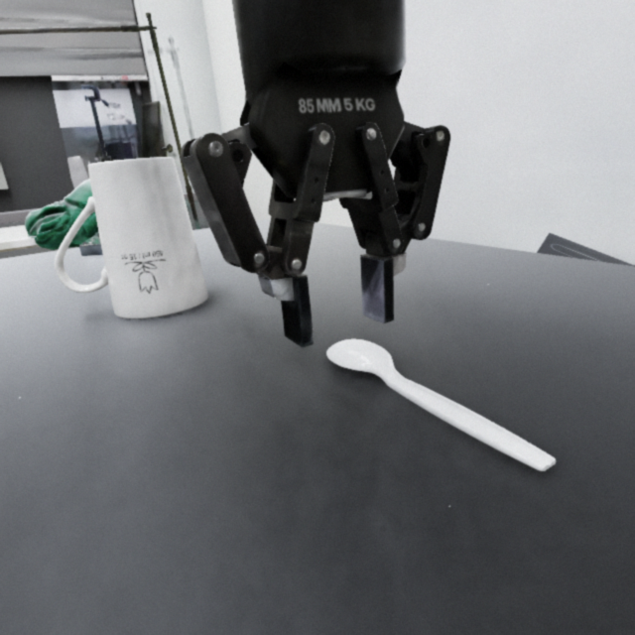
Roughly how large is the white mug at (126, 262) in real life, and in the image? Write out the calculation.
True size ~ 12.7 cm
Opposite edges: (101, 161), (140, 318)
Apparent size = sqrt((140 - 101)**2 + (318 - 161)**2) = 162 px
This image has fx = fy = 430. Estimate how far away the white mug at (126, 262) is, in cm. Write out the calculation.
Depth = focal length * true size / apparent size = 430 * 12.7 / 162 = 33.7 cm
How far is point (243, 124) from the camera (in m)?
0.19
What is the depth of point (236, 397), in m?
0.23
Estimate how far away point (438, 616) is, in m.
0.11
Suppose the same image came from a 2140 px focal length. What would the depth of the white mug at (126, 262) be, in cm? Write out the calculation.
Depth = focal length * true size / apparent size = 2140 * 12.7 / 162 = 167.8 cm
